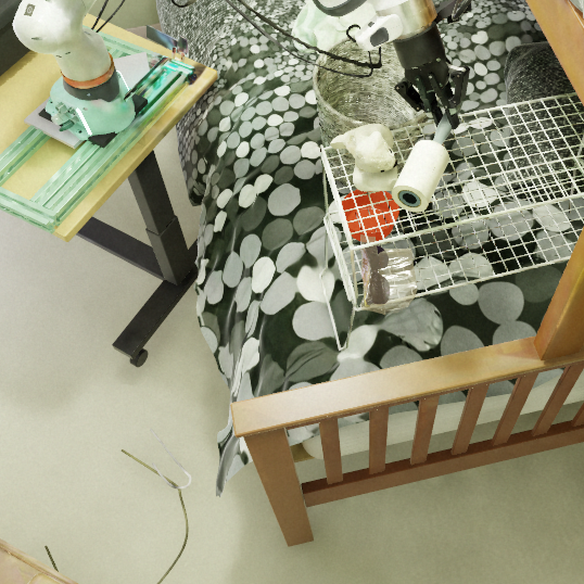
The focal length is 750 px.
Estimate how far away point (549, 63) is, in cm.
180.9
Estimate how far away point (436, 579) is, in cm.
203.4
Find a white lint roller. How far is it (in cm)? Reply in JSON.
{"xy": [423, 168], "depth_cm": 117.0}
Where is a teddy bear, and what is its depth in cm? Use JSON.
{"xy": [375, 166], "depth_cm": 124.2}
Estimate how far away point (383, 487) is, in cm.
184.0
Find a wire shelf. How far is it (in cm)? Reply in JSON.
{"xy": [341, 211], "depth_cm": 128.2}
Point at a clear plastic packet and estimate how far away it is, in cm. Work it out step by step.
Position in the image: (396, 292)
Opposite edges: (362, 280), (415, 280)
Apparent size = 415 − 362 = 53 px
Actual size ≈ 10.0 cm
Depth = focal length × actual size ÷ apparent size = 750 × 10.0 ÷ 53 = 141.5 cm
